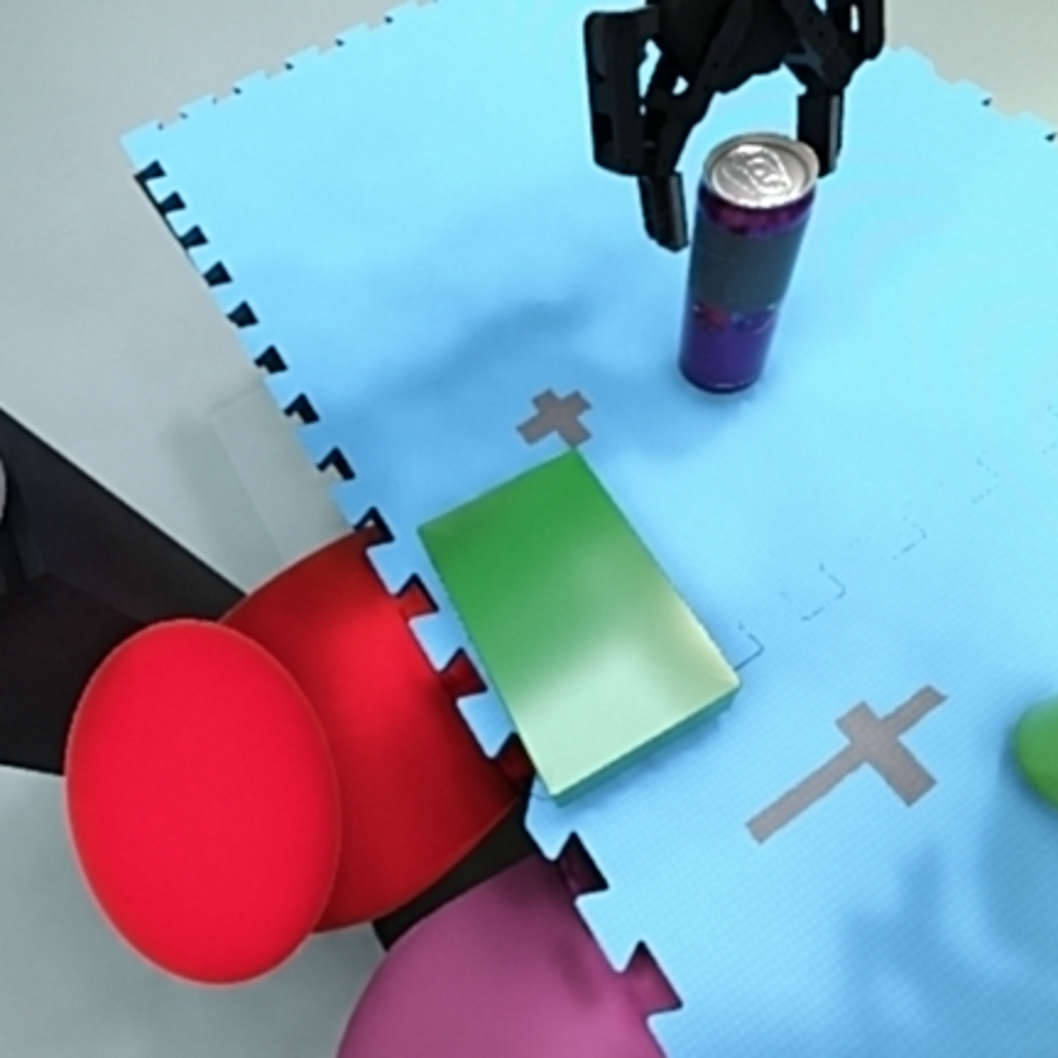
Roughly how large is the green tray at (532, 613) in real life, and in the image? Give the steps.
Real size ≈ 16.3 cm
Edge pixels: (512, 477), (652, 753)
Size in the image = sqrt((652 - 512)^2 + (753 - 477)^2) = 309 px
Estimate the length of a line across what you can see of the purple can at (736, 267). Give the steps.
Real size ≈ 14.5 cm
Edge pixels: (706, 391), (771, 132)
Size in the image = sqrt((771 - 706)^2 + (391 - 132)^2) = 267 px
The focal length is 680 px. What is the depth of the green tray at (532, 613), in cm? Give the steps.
Distance from the camera = focal length * real size / size in the image = 680 * 16.3 / 309 = 35.9 cm
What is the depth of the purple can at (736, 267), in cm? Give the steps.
Distance from the camera = focal length * real size / size in the image = 680 * 14.5 / 267 = 36.9 cm
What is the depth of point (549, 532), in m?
0.366
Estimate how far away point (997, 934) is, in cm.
30.2
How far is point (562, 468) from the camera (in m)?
0.383
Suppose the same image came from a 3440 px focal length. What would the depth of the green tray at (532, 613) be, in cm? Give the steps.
Distance from the camera = focal length * real size / size in the image = 3440 * 16.3 / 309 = 181.5 cm
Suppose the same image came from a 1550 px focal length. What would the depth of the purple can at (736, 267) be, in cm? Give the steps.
Distance from the camera = focal length * real size / size in the image = 1550 * 14.5 / 267 = 84.2 cm
